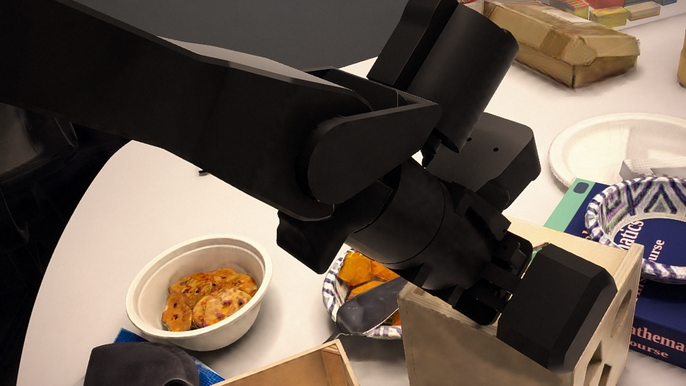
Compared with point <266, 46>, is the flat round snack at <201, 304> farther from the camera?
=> No.
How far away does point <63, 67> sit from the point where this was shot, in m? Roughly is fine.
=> 0.19 metres.
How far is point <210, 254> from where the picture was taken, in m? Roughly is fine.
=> 0.73 metres.
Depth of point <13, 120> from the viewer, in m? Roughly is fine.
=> 1.64 metres.
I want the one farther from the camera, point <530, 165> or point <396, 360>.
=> Point <396, 360>.
